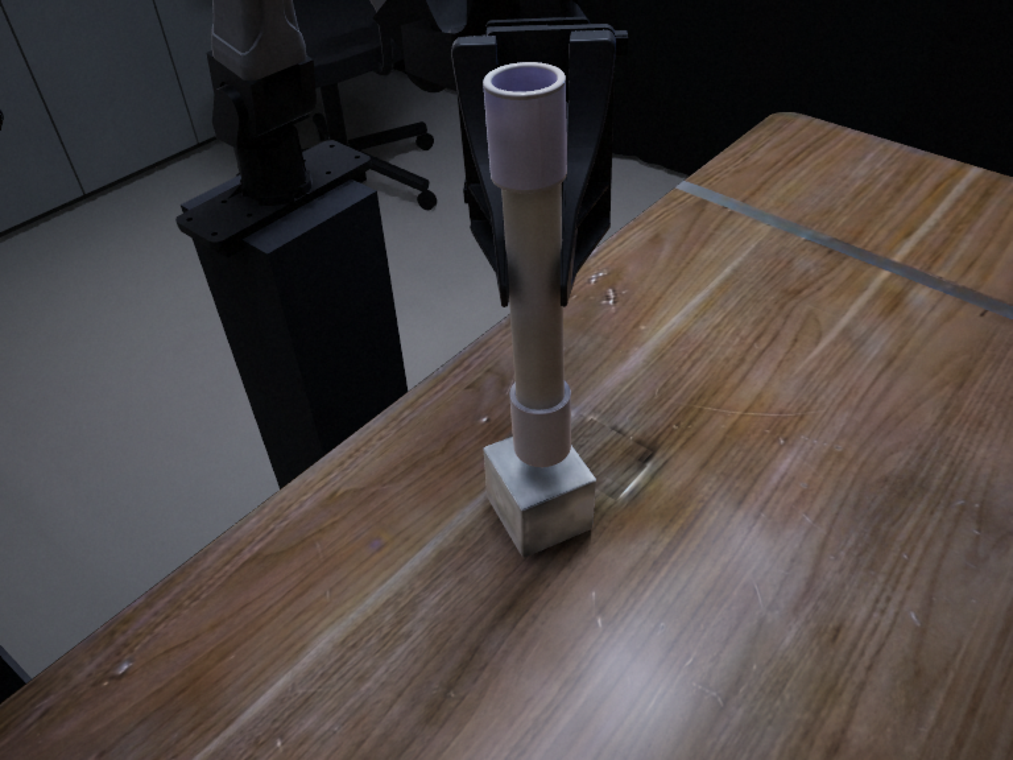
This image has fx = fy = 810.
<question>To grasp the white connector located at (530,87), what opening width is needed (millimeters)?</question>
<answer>~33 mm</answer>
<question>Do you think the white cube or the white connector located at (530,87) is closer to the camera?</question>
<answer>the white connector</answer>
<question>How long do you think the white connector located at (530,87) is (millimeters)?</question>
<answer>~54 mm</answer>
